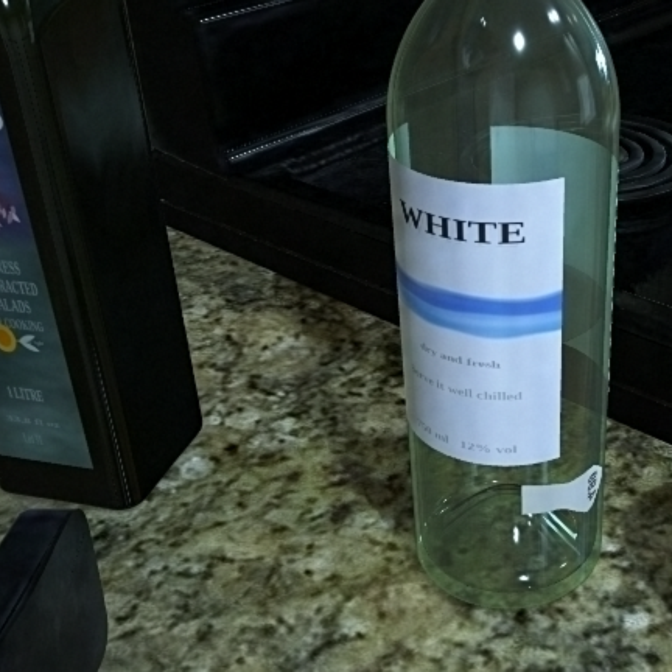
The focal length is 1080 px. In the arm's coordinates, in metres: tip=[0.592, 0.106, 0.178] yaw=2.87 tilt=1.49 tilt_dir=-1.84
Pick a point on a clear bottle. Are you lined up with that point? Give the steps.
Clear bottle: at (534, 349)
Going straight down, the gripper lands: below the image
Error right in the image ≈ 0.021 m
Error up in the image ≈ 0.189 m
Image right, in the arm's axes = (cos(yaw), sin(yaw)) = (cos(2.87), sin(2.87)) = (-0.963, 0.268)
Image up, in the arm's axes = (-sin(yaw), cos(yaw)) = (-0.268, -0.963)
Move = error right × image right + error up × image up = 0.021 × (-0.963, 0.268) + 0.189 × (-0.268, -0.963) = (-0.071, -0.176) m
Target = tip + move = (0.592, 0.106) + (-0.071, -0.176) = (0.521, -0.070) m
Length of the move = √((-0.071)² + (-0.176)²) = 0.190 m
Lined up (within 0.02 m)? 0.190 ≥ 0.02, so no
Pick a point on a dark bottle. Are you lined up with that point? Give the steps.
Dark bottle: at (44, 346)
Going straight down, the gripper lands: below the image
Error right in the image ≈ -0.170 m
Error up in the image ≈ 0.255 m
Image right, in the arm's axes = (cos(yaw), sin(yaw)) = (cos(2.87), sin(2.87)) = (-0.963, 0.268)
Image up, in the arm's axes = (-sin(yaw), cos(yaw)) = (-0.268, -0.963)
Move = error right × image right + error up × image up = -0.170 × (-0.963, 0.268) + 0.255 × (-0.268, -0.963) = (0.095, -0.291) m
Target = tip + move = (0.592, 0.106) + (0.095, -0.291) = (0.687, -0.185) m
Length of the move = √(0.095² + (-0.291)²) = 0.306 m
Lined up (within 0.02 m)? 0.306 ≥ 0.02, so no
